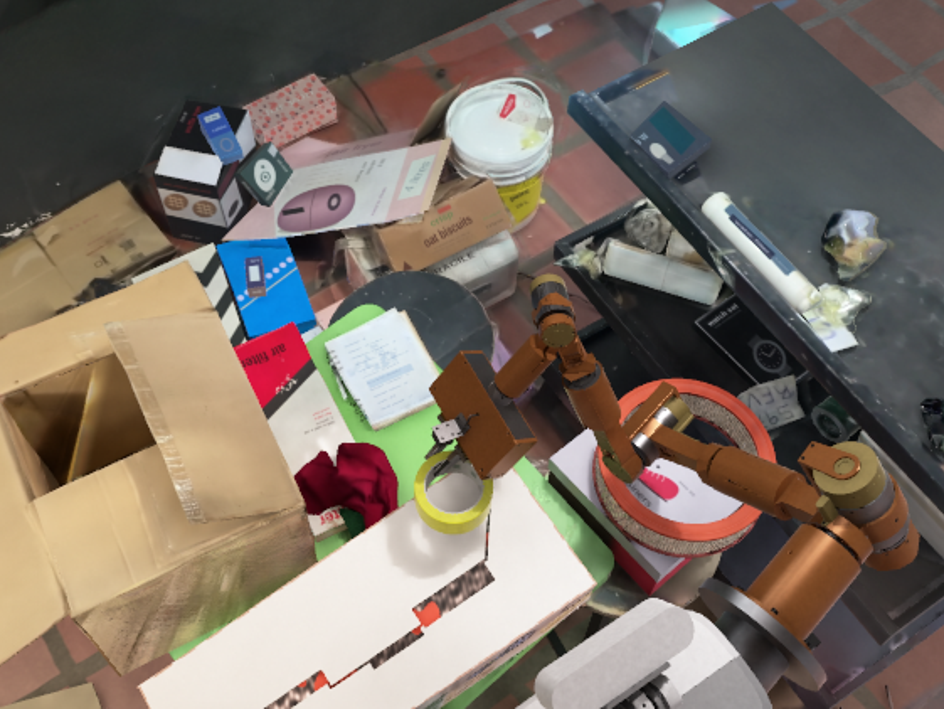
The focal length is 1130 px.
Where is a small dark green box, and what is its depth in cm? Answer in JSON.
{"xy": [256, 174], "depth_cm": 302.3}
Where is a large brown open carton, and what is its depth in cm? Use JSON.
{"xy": [179, 529], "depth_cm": 161.3}
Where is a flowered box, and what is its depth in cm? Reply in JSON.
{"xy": [290, 106], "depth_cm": 330.7}
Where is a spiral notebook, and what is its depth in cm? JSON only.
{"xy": [367, 362], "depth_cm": 208.5}
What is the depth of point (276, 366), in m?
2.06
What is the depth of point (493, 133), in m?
2.95
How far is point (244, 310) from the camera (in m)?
2.91
